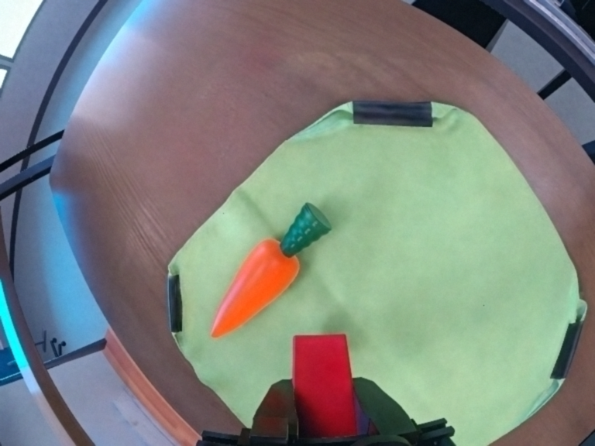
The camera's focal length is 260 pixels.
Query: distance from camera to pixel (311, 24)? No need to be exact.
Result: roughly 16 cm
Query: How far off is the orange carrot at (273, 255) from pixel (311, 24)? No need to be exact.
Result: roughly 18 cm
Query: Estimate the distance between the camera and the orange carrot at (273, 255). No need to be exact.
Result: roughly 14 cm
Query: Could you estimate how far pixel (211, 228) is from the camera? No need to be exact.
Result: roughly 18 cm
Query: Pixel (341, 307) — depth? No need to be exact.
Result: roughly 15 cm
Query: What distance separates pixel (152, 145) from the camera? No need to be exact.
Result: roughly 21 cm
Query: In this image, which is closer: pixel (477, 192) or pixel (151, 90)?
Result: pixel (477, 192)
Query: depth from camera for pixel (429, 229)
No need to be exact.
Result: roughly 14 cm
